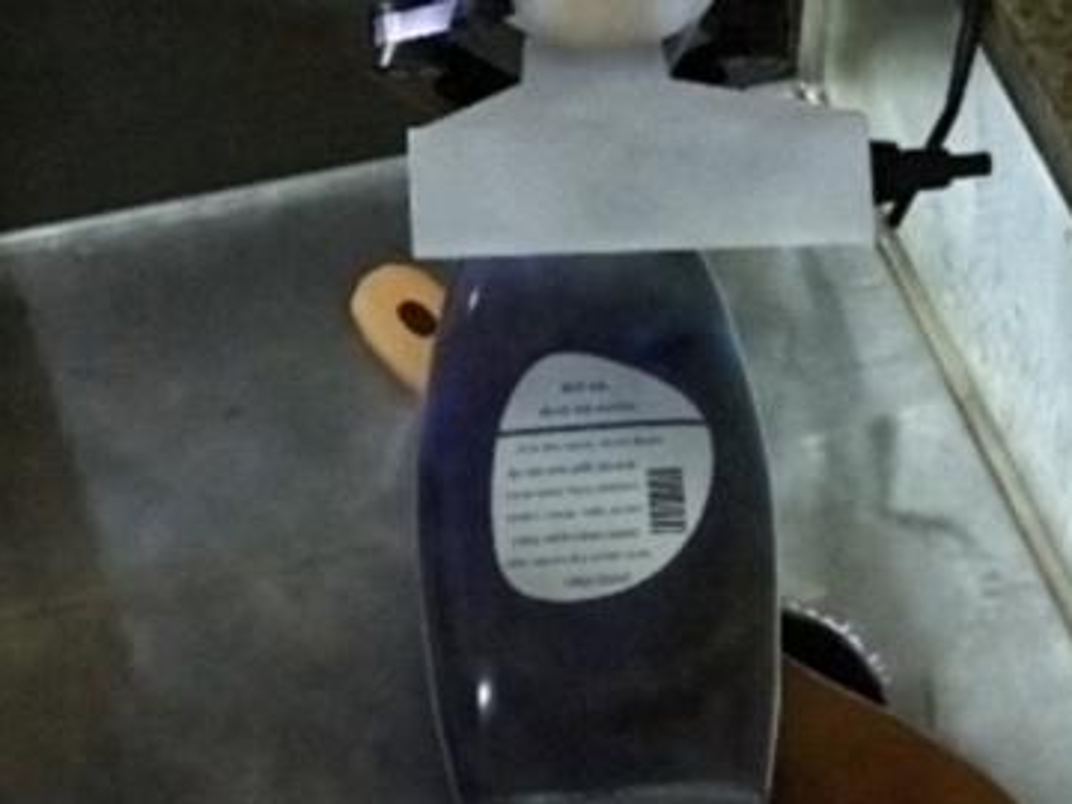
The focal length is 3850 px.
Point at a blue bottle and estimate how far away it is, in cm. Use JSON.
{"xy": [650, 573], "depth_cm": 118.1}
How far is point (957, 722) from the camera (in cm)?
124.1
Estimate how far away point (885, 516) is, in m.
1.29
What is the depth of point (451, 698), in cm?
117.4
